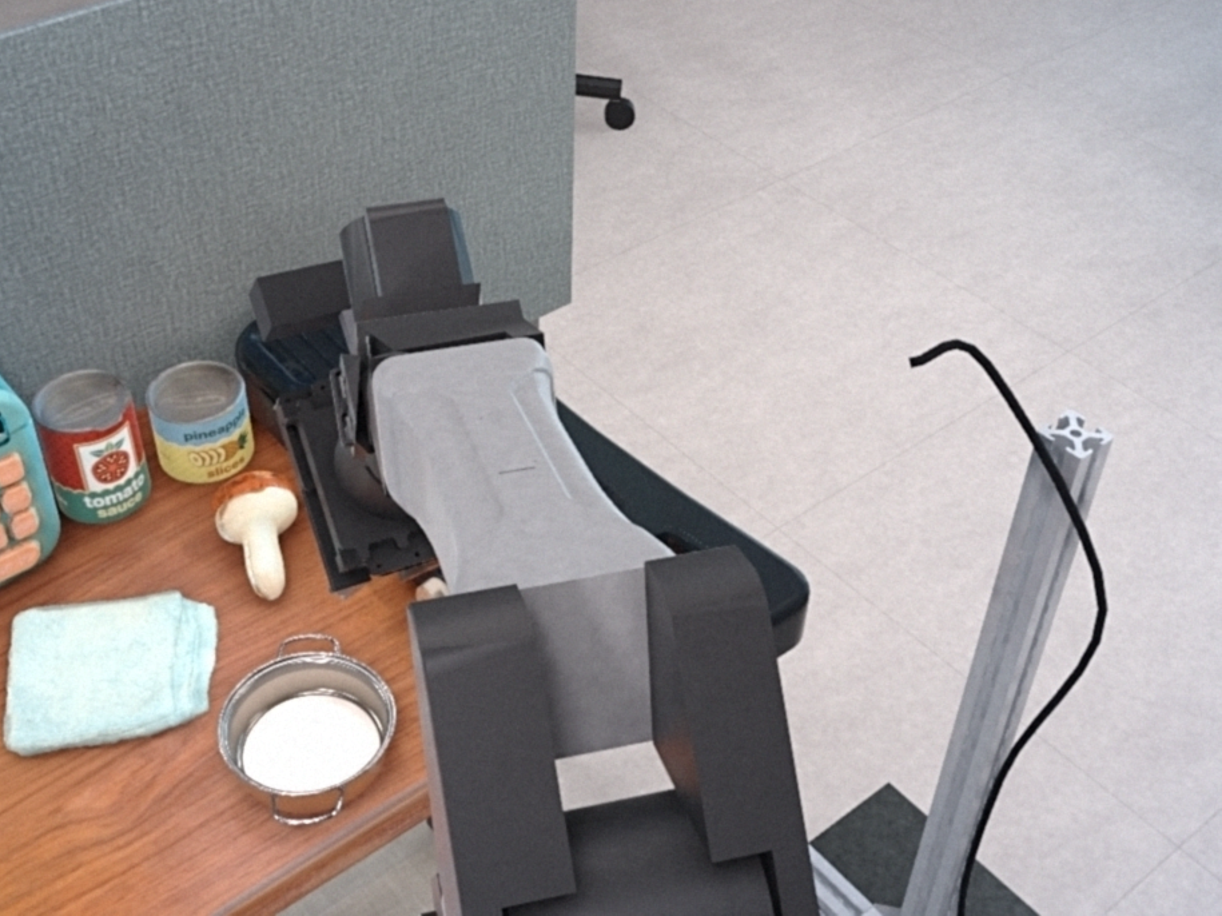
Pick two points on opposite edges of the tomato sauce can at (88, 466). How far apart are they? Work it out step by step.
Actual size ~ 6.1 cm
Edges: (50, 476), (144, 454)
Apparent size = sqrt((144 - 50)**2 + (476 - 454)**2) = 97 px
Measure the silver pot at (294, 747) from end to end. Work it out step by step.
Actual size ~ 9.8 cm
Edges: (247, 790), (370, 667)
Apparent size = sqrt((370 - 247)**2 + (790 - 667)**2) = 174 px
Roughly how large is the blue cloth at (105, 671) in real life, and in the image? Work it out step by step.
Actual size ~ 12.2 cm
Edges: (6, 684), (214, 658)
Apparent size = sqrt((214 - 6)**2 + (684 - 658)**2) = 210 px
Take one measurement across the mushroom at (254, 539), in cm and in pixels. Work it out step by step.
Actual size ~ 7.8 cm
Edges: (254, 471), (254, 589)
Apparent size = 589 - 471 = 118 px
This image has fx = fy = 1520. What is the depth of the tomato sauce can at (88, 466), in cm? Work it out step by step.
Distance from the camera = focal length * actual size / apparent size = 1520 * 6.1 / 97 = 95.6 cm
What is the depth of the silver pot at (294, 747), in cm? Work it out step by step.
Distance from the camera = focal length * actual size / apparent size = 1520 * 9.8 / 174 = 85.6 cm
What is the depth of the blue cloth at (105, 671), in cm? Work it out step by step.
Distance from the camera = focal length * actual size / apparent size = 1520 * 12.2 / 210 = 88.3 cm
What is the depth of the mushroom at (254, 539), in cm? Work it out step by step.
Distance from the camera = focal length * actual size / apparent size = 1520 * 7.8 / 118 = 100.5 cm
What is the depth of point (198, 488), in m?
1.05
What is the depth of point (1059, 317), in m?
2.31
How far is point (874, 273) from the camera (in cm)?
240.2
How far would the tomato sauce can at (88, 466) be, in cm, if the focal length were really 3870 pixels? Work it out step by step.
Distance from the camera = focal length * actual size / apparent size = 3870 * 6.1 / 97 = 243.4 cm
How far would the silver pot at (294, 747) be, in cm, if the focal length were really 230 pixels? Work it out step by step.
Distance from the camera = focal length * actual size / apparent size = 230 * 9.8 / 174 = 13.0 cm
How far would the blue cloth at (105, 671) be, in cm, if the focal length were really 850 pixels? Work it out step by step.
Distance from the camera = focal length * actual size / apparent size = 850 * 12.2 / 210 = 49.4 cm
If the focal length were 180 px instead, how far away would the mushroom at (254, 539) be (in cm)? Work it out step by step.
Distance from the camera = focal length * actual size / apparent size = 180 * 7.8 / 118 = 11.9 cm
